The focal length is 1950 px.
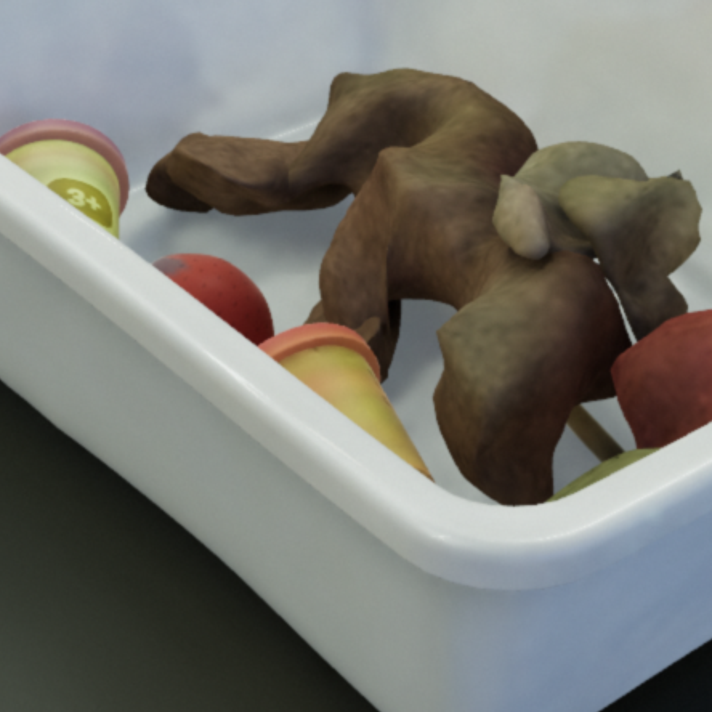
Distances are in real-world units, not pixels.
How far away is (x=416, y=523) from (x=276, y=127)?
14.47 inches

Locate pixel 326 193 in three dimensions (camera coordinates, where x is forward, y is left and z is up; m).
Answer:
(0.701, 0.011, 0.058)

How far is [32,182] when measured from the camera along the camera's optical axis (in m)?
0.534

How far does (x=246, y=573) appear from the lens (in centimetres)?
54.7

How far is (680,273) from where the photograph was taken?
0.686 m

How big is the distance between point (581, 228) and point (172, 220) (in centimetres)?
19.3

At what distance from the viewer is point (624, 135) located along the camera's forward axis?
69.5 centimetres

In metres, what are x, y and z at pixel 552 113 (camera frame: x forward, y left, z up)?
(0.719, -0.072, 0.089)

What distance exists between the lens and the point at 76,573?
566mm

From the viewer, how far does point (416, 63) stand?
30.30 inches

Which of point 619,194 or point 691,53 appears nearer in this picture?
point 619,194

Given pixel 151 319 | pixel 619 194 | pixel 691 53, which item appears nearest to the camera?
pixel 151 319

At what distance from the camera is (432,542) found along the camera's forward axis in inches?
16.61

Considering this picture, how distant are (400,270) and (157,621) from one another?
0.142 metres

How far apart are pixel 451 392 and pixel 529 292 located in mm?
37

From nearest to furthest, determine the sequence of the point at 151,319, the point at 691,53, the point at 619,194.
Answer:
the point at 151,319, the point at 619,194, the point at 691,53

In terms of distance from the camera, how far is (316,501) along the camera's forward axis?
48.6cm

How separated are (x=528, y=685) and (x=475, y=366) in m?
0.110

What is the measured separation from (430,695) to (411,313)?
8.39 inches

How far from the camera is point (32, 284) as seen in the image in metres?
0.574

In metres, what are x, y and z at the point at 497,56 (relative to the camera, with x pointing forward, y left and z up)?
(0.734, -0.053, 0.112)
